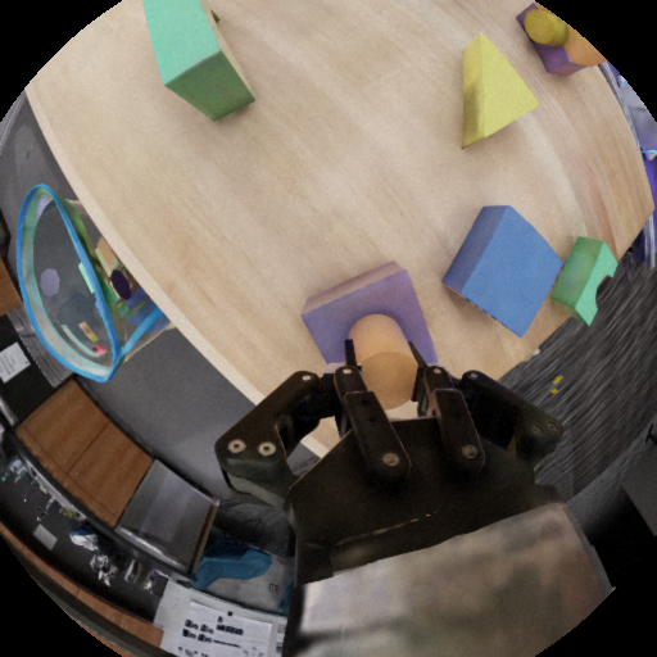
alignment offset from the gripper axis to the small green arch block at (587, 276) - Right by 8 in, up by 2 in
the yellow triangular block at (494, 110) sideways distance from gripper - Right by 3 in
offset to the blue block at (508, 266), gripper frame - Right by 4 in, up by 2 in, forward by 0 in
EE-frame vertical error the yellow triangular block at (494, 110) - Up by 7 in
